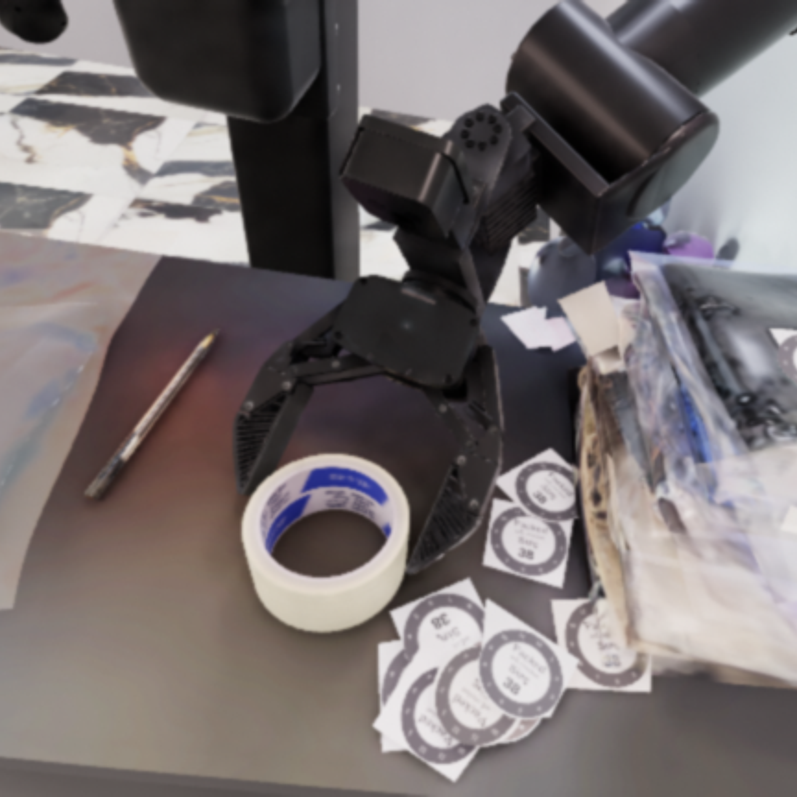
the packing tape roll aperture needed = 8.7 centimeters
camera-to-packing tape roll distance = 35.5 centimeters
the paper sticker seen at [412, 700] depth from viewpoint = 32.4 centimeters
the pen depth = 39.1 centimeters
